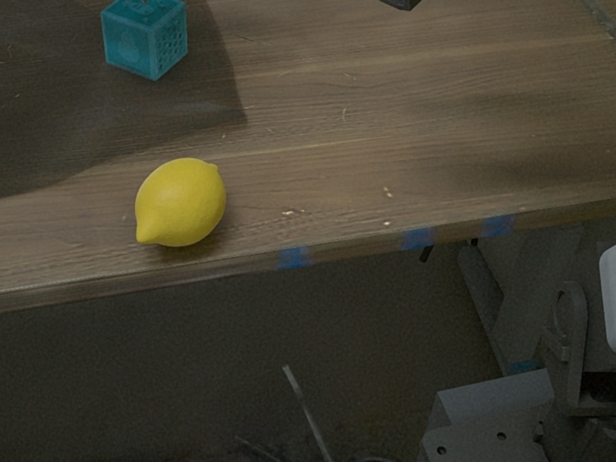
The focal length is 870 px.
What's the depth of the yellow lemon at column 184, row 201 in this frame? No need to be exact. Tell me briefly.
0.61 m from the camera.
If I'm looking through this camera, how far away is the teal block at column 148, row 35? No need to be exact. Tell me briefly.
Roughly 0.75 m from the viewpoint.
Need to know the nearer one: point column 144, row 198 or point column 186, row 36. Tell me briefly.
point column 144, row 198
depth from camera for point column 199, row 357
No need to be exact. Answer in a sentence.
It's 1.64 m away.
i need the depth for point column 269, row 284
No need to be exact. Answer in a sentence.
It's about 1.78 m away.
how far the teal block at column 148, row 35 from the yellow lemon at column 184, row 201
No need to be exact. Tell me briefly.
Somewhere around 0.21 m.
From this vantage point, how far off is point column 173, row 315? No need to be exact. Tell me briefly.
Somewhere near 1.71 m.
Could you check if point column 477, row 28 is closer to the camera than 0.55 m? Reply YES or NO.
NO.
